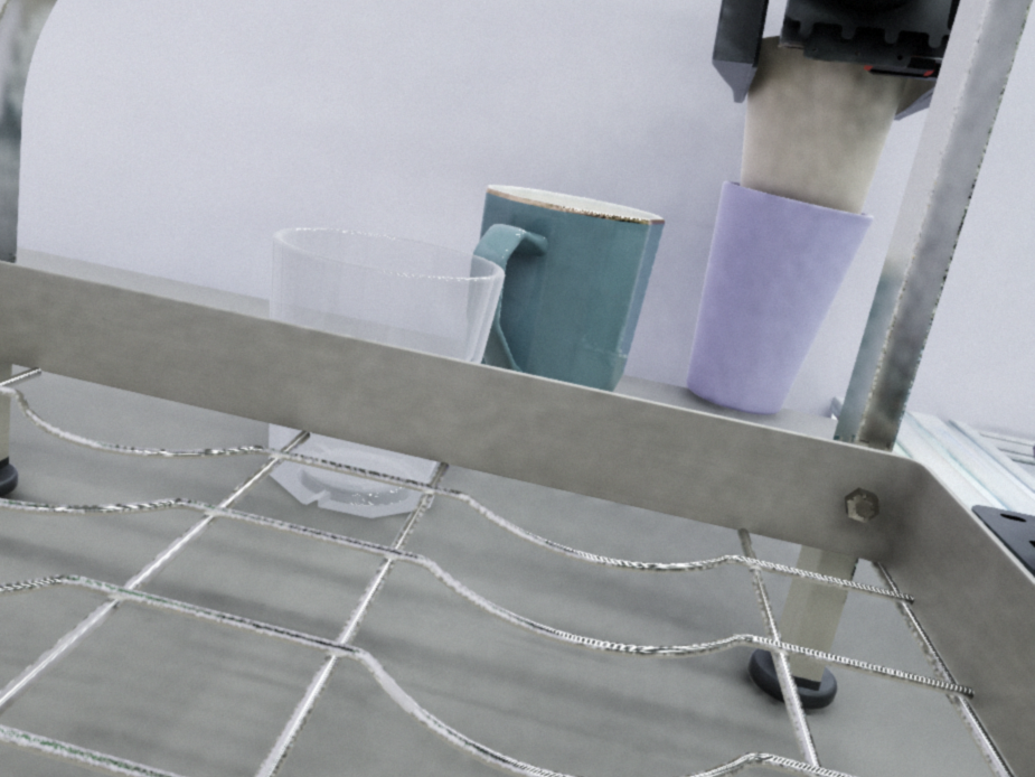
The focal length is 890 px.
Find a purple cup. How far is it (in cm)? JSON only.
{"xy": [777, 301], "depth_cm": 51.4}
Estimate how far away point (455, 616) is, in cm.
26.7
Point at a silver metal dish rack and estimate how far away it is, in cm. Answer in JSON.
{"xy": [948, 597], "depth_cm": 19.4}
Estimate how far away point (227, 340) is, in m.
0.249
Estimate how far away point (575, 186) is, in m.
0.631
